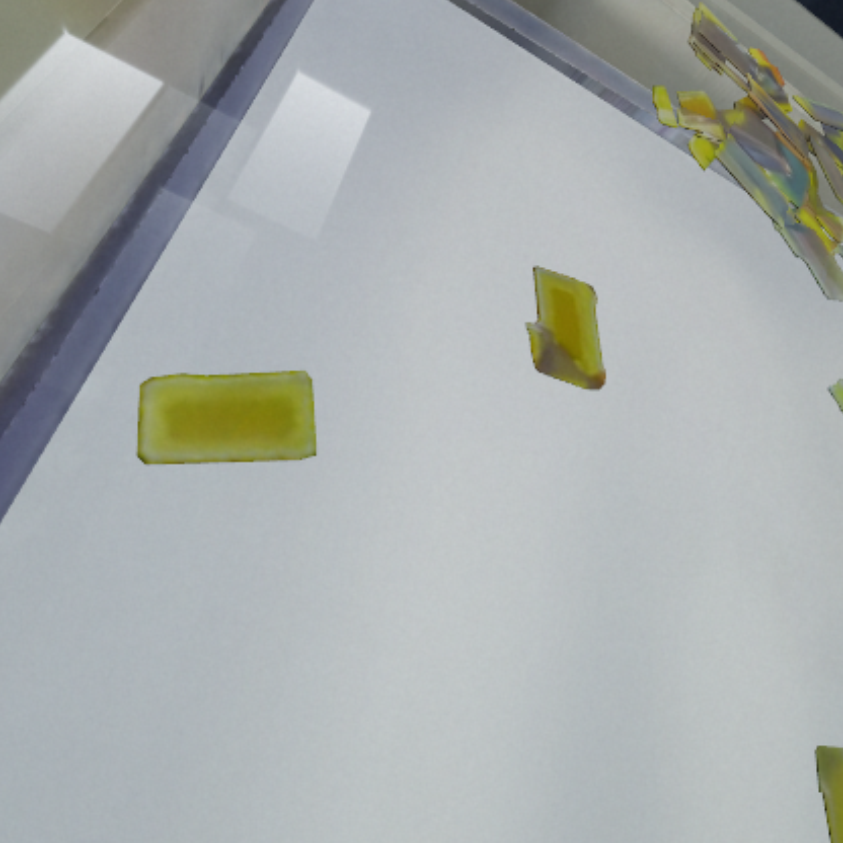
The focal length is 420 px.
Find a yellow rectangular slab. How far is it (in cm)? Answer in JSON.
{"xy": [213, 410], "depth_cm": 9.3}
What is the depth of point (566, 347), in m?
0.13
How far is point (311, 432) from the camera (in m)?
0.10
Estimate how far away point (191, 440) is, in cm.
9.0
